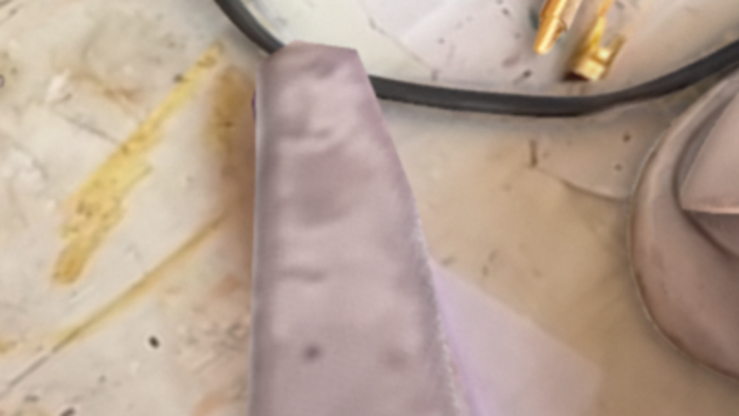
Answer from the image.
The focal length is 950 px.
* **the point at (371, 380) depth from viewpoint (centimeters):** 11.4
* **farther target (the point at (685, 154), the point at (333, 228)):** point at (685, 154)
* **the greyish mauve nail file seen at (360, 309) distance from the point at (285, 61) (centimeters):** 3.6
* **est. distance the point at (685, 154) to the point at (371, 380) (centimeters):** 11.1
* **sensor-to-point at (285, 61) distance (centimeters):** 12.8
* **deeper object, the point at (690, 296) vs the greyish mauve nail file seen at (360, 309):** point at (690, 296)
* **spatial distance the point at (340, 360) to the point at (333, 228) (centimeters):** 1.7
